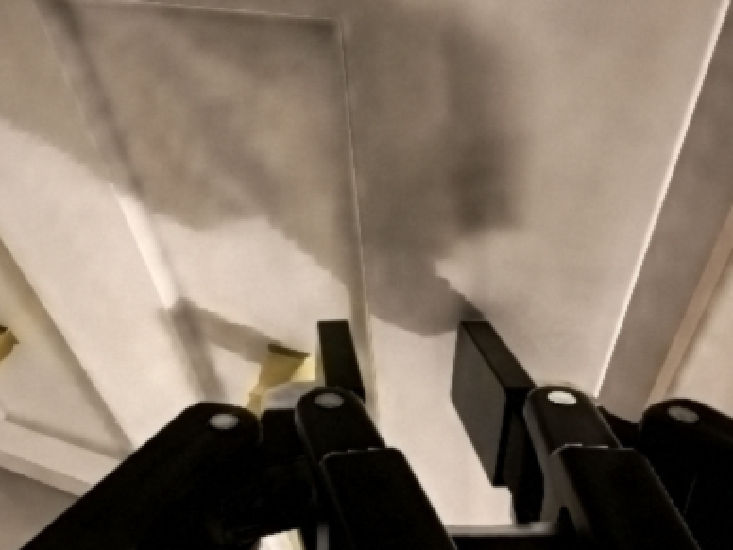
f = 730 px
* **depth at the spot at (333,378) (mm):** 138
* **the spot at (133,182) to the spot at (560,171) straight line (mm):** 107
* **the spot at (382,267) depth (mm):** 170
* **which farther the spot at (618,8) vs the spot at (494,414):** spot at (494,414)
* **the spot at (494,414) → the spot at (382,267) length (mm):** 45
